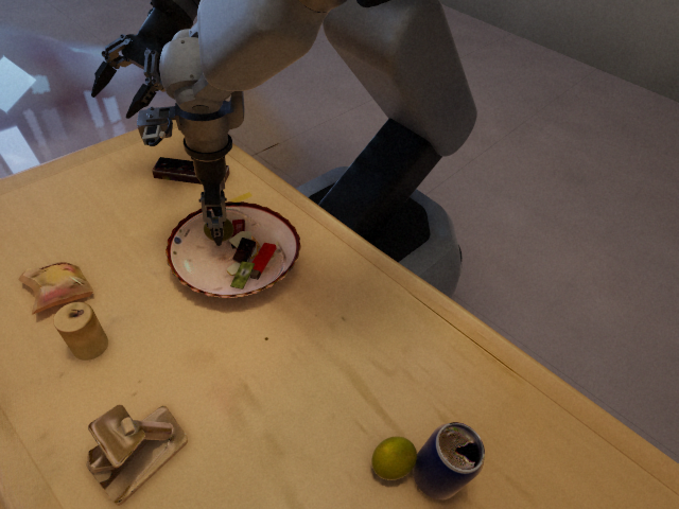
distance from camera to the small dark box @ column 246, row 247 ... 79 cm
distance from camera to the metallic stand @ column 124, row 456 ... 50 cm
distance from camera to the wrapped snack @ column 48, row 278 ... 70 cm
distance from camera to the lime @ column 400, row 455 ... 57 cm
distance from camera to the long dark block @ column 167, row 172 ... 94 cm
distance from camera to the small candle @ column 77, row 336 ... 61 cm
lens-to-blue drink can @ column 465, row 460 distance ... 52 cm
